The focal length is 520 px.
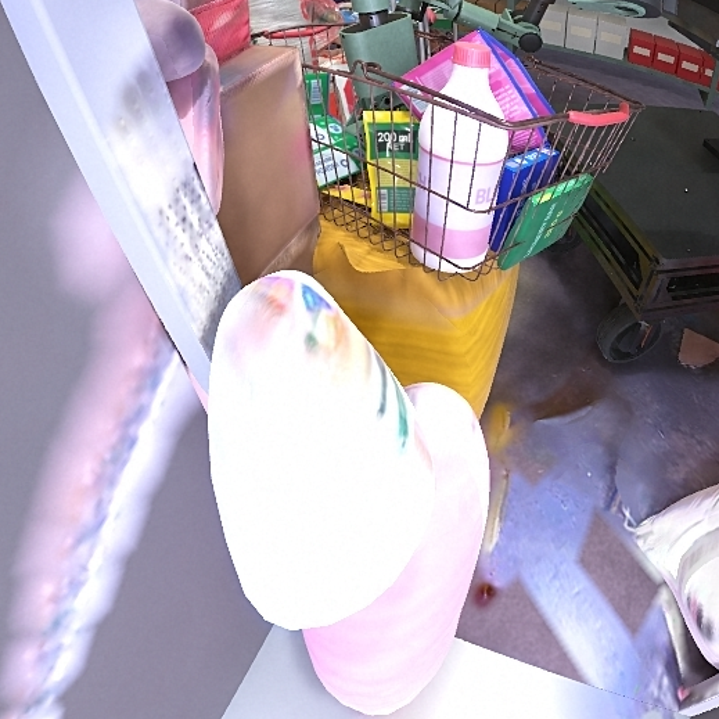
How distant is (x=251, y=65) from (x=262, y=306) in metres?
0.294

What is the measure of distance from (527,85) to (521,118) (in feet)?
0.145

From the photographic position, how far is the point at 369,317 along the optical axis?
2.207ft

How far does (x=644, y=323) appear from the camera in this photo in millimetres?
881

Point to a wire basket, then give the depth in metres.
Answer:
[532,123], 0.371 metres

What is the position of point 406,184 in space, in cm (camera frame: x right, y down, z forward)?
(6.0, -21.2, 61.5)

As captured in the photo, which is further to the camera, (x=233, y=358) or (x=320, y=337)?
(x=233, y=358)

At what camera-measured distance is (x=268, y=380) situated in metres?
0.240

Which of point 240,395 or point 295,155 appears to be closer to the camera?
point 240,395

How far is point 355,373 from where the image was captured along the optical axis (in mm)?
246

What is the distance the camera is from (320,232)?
642 millimetres

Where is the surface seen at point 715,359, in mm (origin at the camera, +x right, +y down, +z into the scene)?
(818, -21, 1018)

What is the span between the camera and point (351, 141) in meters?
0.724

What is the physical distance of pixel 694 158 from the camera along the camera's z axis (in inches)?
34.87

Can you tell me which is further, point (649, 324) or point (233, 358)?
point (649, 324)

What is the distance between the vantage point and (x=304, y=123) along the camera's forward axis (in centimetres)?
51.4

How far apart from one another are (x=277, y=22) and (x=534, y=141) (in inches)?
26.10

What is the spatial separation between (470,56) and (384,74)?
0.281 feet
